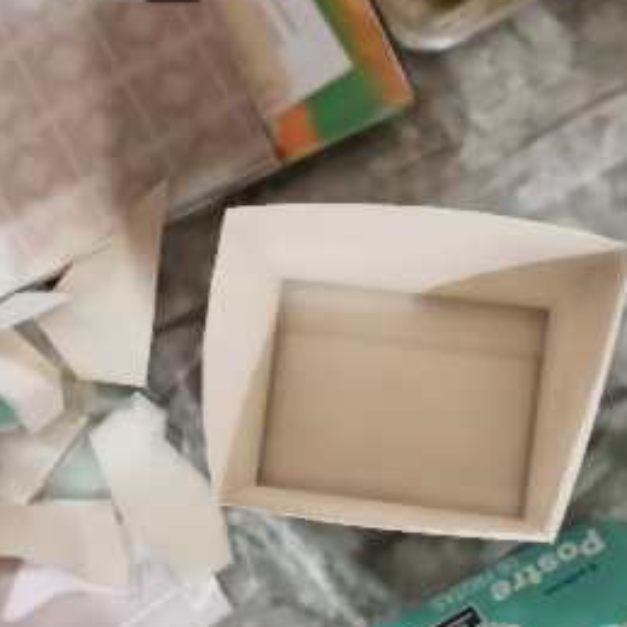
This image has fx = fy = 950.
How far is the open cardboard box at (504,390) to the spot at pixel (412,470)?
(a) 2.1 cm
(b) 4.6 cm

(b)

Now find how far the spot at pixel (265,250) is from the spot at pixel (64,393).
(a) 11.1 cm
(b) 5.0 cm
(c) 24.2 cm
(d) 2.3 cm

(a)

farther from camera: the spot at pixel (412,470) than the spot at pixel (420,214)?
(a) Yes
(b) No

(a)

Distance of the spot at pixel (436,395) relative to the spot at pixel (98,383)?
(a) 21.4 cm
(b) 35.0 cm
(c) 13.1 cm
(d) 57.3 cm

(c)

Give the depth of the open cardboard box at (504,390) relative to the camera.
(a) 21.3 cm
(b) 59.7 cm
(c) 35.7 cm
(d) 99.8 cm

(c)

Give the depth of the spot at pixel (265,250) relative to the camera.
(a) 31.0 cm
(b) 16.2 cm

(a)

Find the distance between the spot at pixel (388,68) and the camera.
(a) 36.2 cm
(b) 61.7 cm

(a)

